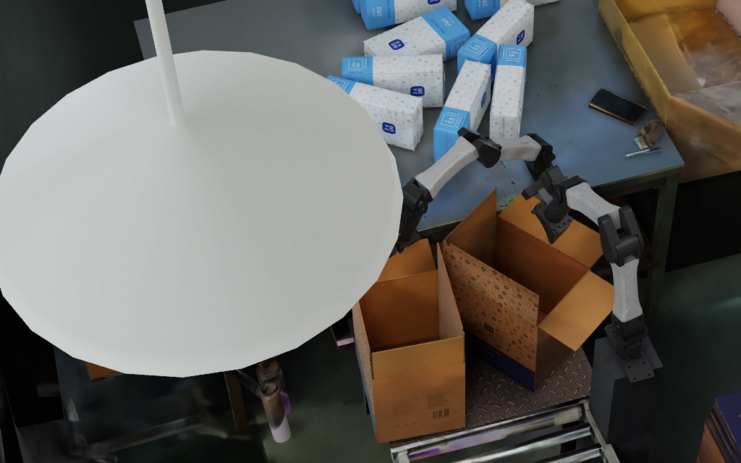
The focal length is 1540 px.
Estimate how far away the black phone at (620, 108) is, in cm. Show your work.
Physical size ~ 16.6 cm
Opposite edges: (593, 97), (641, 117)
Size in pixels = sqrt((641 - 593)**2 + (117 - 97)**2) = 52 px
Depth = focal length * physical size / size in pixels = 1540 * 16.6 / 52 = 491.6 cm
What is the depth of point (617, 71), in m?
4.884
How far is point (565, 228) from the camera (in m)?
4.252
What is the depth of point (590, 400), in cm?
443.4
